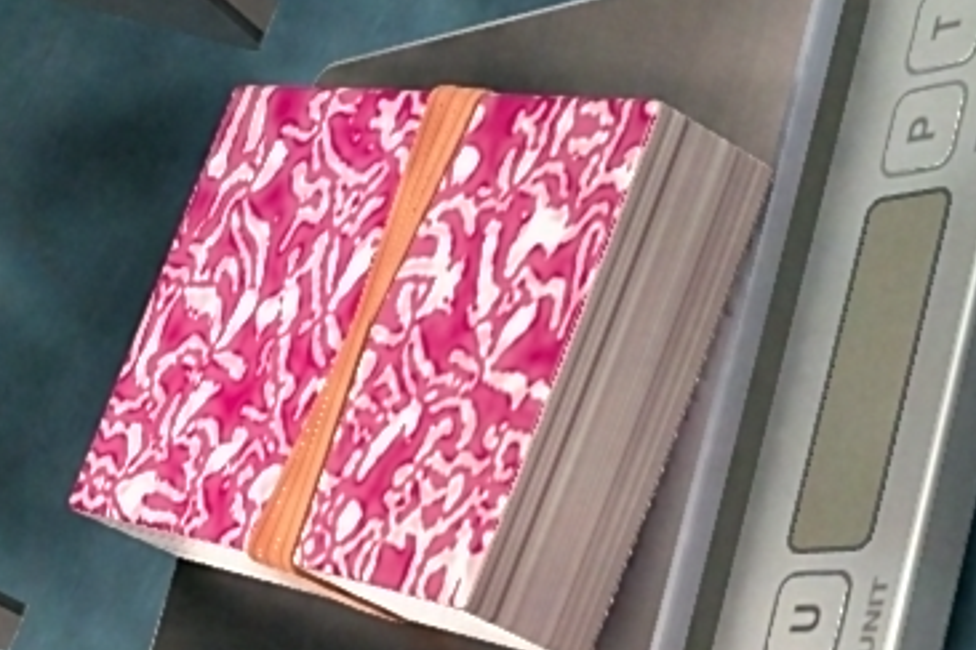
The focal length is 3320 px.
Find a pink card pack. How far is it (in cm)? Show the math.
Pixel: (534, 366)
Edge pixels: (323, 596), (516, 96)
Apparent size = sqrt((516 - 323)^2 + (596 - 96)^2) = 536 px
Actual size: about 6.1 cm
Depth = focal length * actual size / apparent size = 3320 * 6.1 / 536 = 37.8 cm
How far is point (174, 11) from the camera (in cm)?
42.6
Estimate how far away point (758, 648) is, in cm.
35.4
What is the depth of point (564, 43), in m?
0.41
